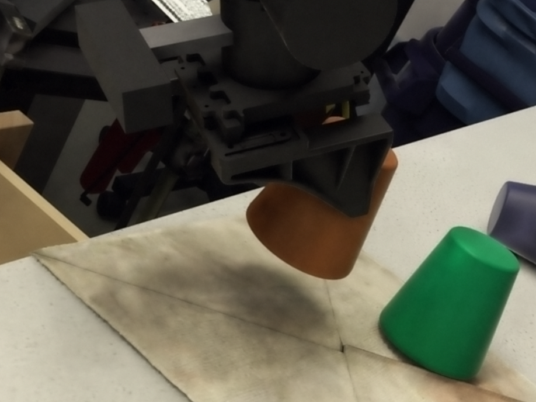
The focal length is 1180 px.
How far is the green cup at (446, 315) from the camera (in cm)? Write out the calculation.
True size ≈ 9.8 cm
Edges: (416, 362), (497, 241)
Apparent size = √((497 − 416)² + (362 − 241)²) = 146 px
Depth = focal length × true size / apparent size = 1180 × 9.8 / 146 = 79.2 cm
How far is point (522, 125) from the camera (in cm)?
137.0
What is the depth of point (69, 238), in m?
0.833
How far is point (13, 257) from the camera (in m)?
0.861
